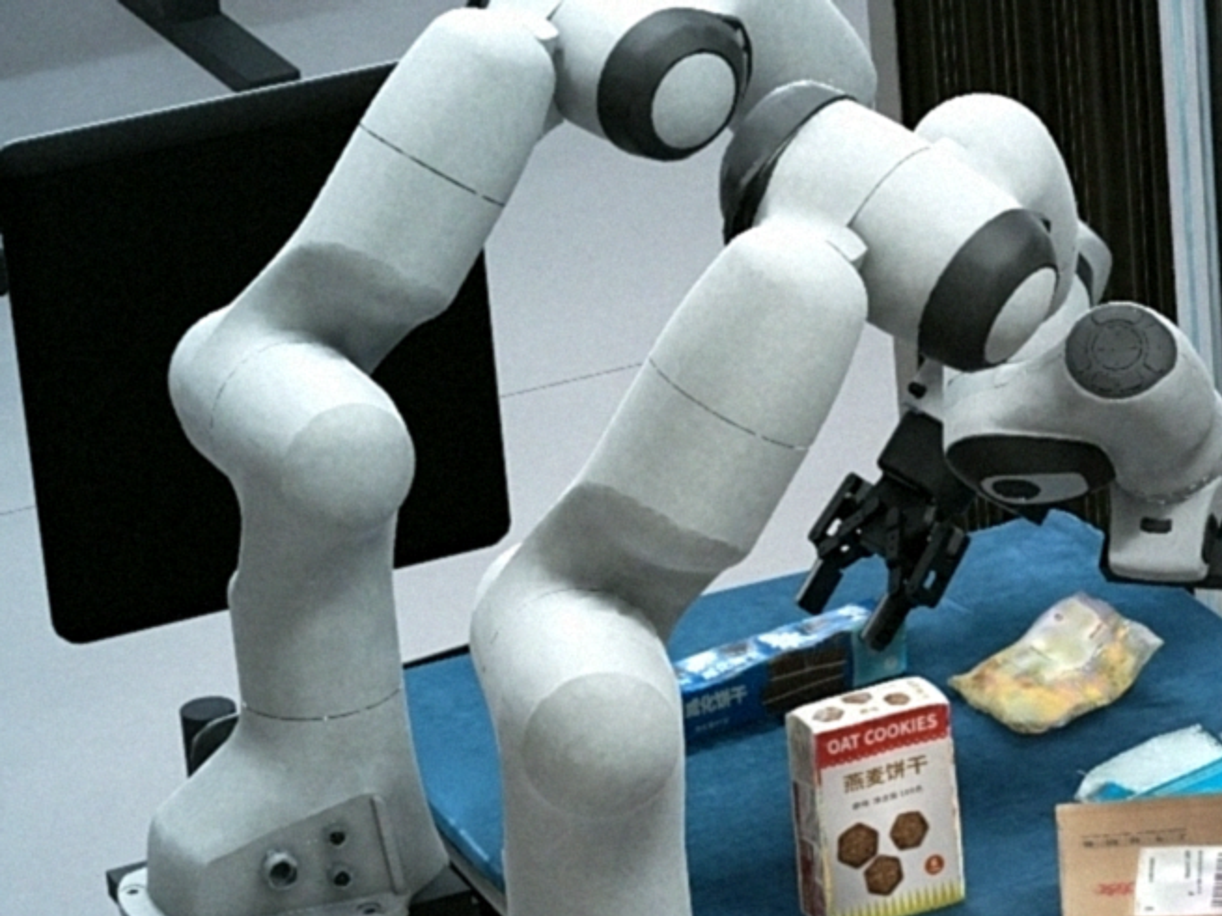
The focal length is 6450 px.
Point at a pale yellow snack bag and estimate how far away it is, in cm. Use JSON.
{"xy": [1069, 659], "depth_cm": 459.6}
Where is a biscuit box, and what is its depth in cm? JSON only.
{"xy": [887, 758], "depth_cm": 424.8}
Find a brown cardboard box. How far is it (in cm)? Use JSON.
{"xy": [1127, 877], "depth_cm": 415.8}
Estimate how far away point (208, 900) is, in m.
4.300
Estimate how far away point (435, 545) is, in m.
5.330
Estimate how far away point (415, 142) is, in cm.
420.0
